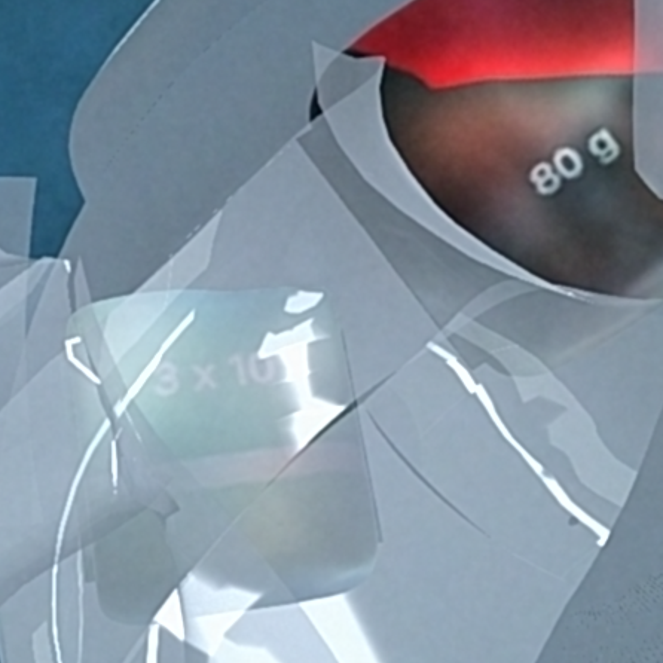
What is the depth value of the point at <403, 100>? Give it in inches. Number only.
15.2
Estimate the true distance between the point at <488, 57> and the point at <427, 186>. Give it in inches. Number only.
1.1
Estimate, in the real 3D scene, the distance from the point at <476, 9> to the point at <403, 100>. Give it in inches. Number only.
0.9
Give me the depth of the point at <409, 33>. Give it in inches. Number only.
15.6
Estimate, in the real 3D scene, the distance from the point at <599, 43> to the point at <409, 33>. Give it in inches. Number only.
1.5
